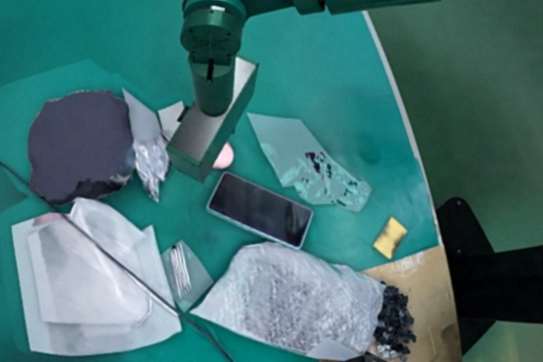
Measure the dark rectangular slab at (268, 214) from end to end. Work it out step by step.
Actual span ≈ 16.2 cm
Edges: (213, 190), (306, 231)
Span in the image = √((306 - 213)² + (231 - 190)²) = 102 px
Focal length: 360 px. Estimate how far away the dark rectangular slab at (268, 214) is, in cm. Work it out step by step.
Distance from the camera = focal length × actual span / span in the image = 360 × 16.2 / 102 = 57.2 cm
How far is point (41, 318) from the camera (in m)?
0.48
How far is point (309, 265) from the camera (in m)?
0.52
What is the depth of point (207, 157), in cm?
41.5
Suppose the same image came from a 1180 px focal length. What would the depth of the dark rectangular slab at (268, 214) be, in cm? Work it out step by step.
Distance from the camera = focal length × actual span / span in the image = 1180 × 16.2 / 102 = 187.4 cm
